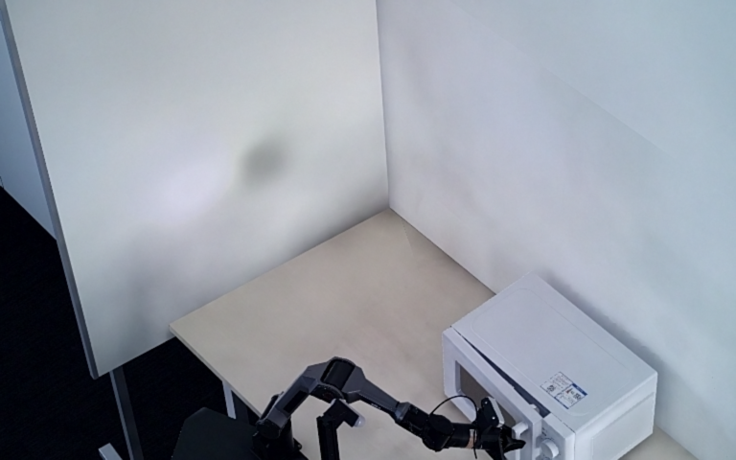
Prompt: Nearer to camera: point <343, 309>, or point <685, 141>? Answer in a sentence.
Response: Point <685, 141> is nearer the lens.

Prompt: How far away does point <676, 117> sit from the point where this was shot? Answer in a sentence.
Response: It's roughly 12.9 feet from the lens.

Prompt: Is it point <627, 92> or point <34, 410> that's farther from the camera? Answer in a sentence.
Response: Point <34, 410> is further away.

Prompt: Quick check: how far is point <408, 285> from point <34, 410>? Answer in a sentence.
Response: That's roughly 4.6 feet.

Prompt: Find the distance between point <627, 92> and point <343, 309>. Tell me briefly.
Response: 4.0 feet

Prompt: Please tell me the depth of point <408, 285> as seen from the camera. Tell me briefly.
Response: 16.4 feet from the camera.

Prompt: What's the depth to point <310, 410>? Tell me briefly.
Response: 15.5 feet.

